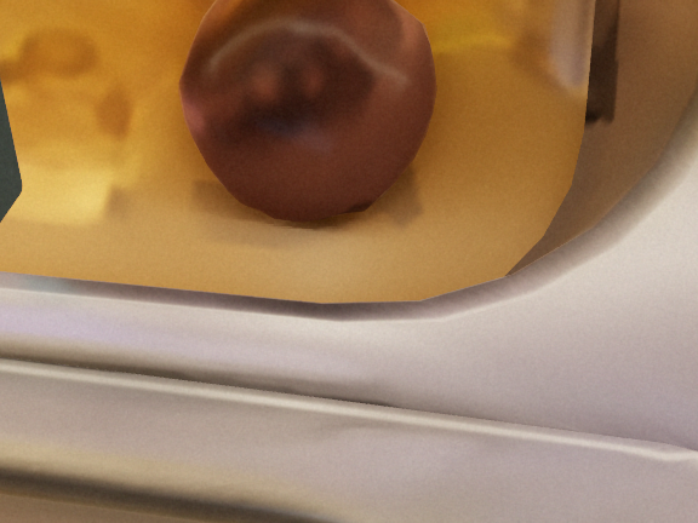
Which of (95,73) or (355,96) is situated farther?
(95,73)

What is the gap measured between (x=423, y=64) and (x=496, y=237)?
4.0cm

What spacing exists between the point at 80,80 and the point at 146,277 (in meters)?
0.051

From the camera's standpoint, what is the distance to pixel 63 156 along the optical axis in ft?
0.705

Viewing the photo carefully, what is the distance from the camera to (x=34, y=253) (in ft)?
0.682

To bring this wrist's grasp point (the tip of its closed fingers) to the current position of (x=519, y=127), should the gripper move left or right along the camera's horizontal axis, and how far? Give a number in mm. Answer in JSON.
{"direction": "right", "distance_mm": 37}

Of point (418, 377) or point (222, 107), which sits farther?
point (222, 107)

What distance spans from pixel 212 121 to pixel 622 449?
105 millimetres

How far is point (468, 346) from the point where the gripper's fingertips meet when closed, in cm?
5.2

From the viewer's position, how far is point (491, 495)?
133 millimetres

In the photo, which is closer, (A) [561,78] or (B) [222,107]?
(B) [222,107]

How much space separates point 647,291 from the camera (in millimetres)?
143

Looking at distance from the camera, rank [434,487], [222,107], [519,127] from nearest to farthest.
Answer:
[434,487] → [222,107] → [519,127]

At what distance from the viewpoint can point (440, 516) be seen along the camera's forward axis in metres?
0.132

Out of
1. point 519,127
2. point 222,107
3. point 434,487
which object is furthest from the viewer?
point 519,127

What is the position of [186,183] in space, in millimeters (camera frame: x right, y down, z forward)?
(-36, -17, 212)

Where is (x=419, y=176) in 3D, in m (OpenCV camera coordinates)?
(0.016, -0.019, 0.211)

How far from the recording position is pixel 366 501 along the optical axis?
0.436ft

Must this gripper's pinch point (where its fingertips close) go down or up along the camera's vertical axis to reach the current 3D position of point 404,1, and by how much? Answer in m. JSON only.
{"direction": "up", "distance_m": 0.039}

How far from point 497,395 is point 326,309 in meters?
0.028

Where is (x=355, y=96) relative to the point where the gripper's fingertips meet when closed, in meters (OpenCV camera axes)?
(0.000, -0.012, 0.088)

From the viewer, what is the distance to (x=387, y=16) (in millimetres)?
198

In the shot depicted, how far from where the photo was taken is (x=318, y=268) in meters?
0.206

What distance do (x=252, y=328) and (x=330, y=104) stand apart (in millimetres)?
66

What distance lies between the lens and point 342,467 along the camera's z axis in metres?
0.134

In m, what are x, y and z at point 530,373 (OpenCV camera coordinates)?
(0.027, 0.016, 0.140)

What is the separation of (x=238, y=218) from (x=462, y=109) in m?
0.056
